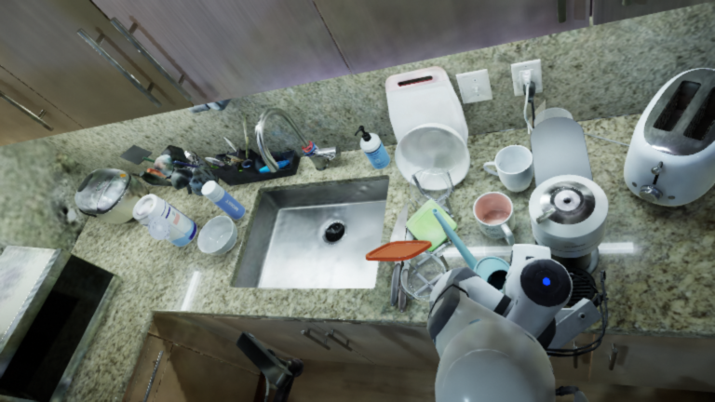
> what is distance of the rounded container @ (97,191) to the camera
170cm
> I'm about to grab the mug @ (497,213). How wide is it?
10cm
